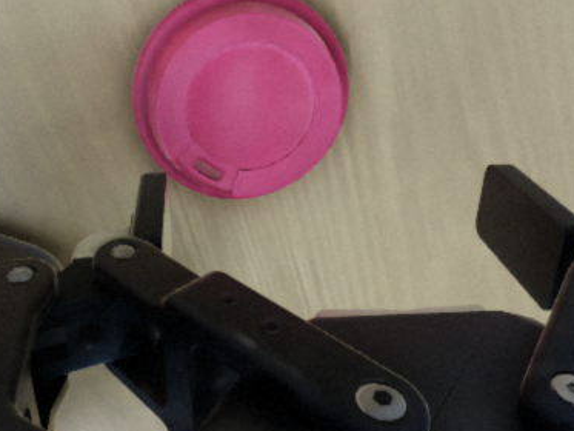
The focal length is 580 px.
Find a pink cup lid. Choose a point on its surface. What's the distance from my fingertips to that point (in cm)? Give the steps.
Where the fingertips would meet: pixel (317, 179), depth ≈ 17.2 cm
Pink cup lid: pixel (277, 93), depth ≈ 24.1 cm
Ahead = object depth - fingertip depth = 24.1 - 17.2 = 6.9 cm
Right of the fingertips ≈ -0.5 cm
Down from the fingertips ≈ -3.4 cm
Distance = sqrt(ahead^2 + right^2 + down^2) = sqrt(6.9^2 + (-0.5)^2 + (-3.4)^2) = 7.7 cm
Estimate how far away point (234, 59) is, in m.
0.231
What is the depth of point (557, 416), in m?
0.070
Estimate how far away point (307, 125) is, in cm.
24.5
